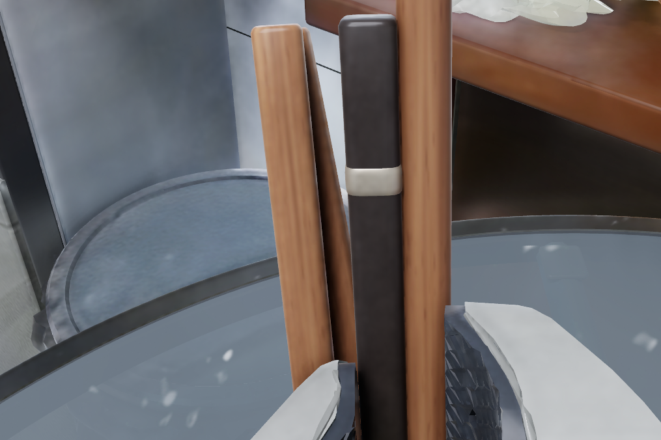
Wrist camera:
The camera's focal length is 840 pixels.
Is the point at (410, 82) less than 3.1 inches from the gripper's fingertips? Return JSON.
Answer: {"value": true}
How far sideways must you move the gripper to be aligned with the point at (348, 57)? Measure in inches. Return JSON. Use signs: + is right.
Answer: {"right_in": -0.3}
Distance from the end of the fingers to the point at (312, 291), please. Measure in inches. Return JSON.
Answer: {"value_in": 0.8}
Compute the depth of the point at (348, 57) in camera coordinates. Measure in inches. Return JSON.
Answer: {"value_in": 4.2}
